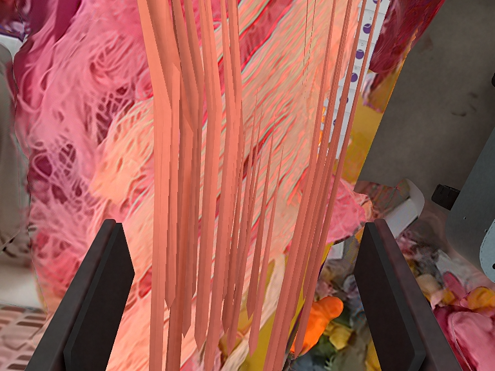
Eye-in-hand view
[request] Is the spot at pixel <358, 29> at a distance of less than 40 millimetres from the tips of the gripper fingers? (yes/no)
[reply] no
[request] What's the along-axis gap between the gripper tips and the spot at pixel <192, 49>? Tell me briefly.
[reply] Approx. 64 millimetres.
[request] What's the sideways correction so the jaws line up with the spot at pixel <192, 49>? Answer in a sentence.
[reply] My estimate is 23 millimetres left.
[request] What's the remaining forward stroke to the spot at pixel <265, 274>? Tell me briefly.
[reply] 8 millimetres from the fingertips.
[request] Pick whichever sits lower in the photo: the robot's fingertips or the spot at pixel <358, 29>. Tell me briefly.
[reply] The robot's fingertips are lower in the photo.
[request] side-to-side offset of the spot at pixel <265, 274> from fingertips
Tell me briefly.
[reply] Roughly 9 millimetres right.
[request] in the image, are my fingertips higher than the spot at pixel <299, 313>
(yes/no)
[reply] Yes.
